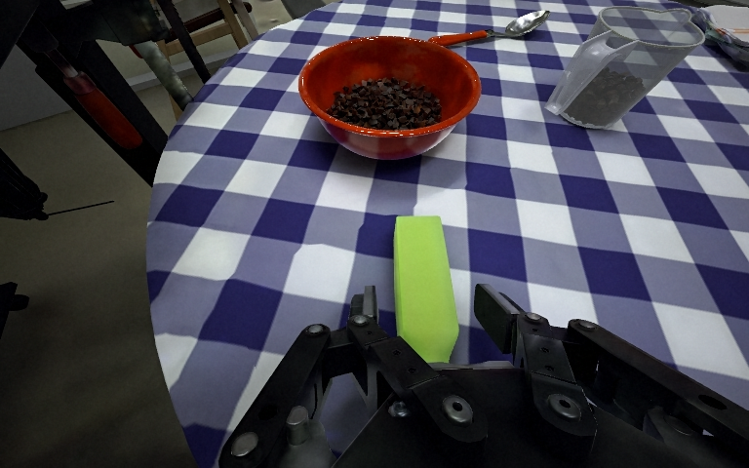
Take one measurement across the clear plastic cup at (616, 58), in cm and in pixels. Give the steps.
True span ≈ 8.0 cm
Edges: (591, 30), (648, 93)
Span in the image = √((648 − 591)² + (93 − 30)²) = 85 px
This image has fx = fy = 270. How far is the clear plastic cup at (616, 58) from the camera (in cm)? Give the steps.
Depth = focal length × true span ÷ span in the image = 270 × 8.0 ÷ 85 = 25.4 cm
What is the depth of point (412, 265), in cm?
17.3
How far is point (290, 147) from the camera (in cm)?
27.7
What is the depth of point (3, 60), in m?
0.122
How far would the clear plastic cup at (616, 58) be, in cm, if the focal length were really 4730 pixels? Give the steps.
Depth = focal length × true span ÷ span in the image = 4730 × 8.0 ÷ 85 = 445.2 cm
